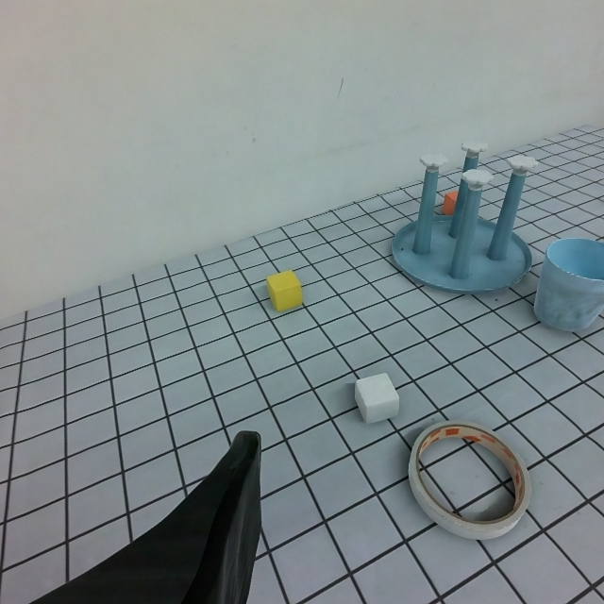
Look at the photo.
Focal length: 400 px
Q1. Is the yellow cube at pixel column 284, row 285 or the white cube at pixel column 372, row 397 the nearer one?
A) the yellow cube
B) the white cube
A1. B)

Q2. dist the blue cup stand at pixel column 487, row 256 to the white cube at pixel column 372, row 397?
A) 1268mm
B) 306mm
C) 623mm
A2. B)

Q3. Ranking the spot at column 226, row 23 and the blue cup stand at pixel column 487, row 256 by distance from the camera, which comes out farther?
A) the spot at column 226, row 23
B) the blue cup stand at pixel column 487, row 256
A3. B)

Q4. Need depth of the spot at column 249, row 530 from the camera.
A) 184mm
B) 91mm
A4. B)

